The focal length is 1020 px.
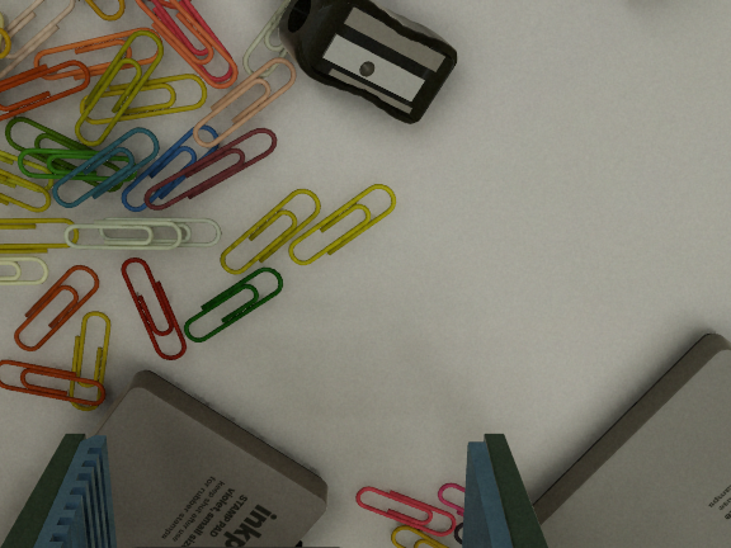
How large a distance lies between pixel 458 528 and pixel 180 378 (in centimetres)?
8.4

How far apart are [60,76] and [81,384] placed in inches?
3.05

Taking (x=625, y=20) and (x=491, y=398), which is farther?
(x=491, y=398)

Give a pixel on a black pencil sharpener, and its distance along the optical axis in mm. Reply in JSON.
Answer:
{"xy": [378, 47], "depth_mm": 210}

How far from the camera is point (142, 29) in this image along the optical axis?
0.220 metres

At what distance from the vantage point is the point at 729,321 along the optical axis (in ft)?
0.827

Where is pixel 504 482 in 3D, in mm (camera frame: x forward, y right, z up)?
(164, 22, -34)

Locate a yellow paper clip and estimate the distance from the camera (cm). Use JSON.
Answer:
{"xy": [353, 235], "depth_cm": 24.0}

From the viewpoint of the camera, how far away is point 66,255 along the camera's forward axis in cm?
24.2

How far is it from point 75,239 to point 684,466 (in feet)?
0.517

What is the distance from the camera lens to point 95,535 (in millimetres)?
170

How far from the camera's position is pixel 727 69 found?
22.8 cm

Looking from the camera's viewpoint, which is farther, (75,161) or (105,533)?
(75,161)

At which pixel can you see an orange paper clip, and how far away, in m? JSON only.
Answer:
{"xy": [62, 395], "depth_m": 0.252}

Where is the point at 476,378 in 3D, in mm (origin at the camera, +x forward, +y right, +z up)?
(257, 28, -26)

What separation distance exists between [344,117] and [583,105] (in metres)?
0.054

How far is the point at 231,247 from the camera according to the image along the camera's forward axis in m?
0.240

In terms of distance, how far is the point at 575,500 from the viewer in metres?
0.254

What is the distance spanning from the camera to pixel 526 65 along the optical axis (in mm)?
227

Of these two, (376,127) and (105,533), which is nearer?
(105,533)
